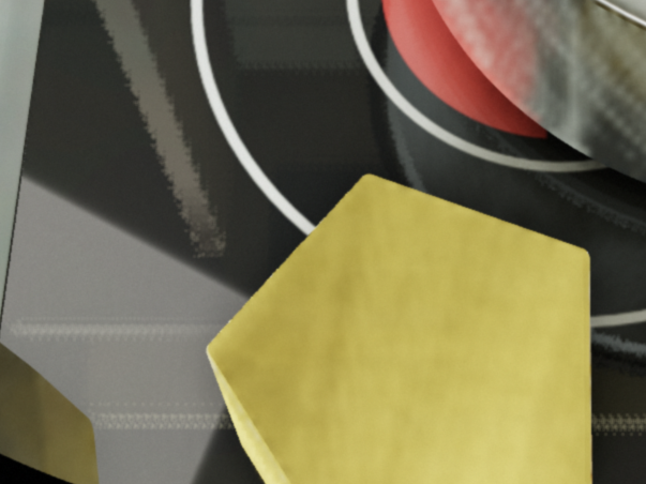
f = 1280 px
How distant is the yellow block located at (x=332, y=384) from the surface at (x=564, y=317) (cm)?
2.5 cm
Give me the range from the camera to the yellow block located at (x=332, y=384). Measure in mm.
127 mm
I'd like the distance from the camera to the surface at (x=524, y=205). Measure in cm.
17.8 cm
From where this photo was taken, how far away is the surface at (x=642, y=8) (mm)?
129 mm
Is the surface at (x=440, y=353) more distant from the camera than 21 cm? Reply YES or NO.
NO
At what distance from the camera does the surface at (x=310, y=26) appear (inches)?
7.5 in
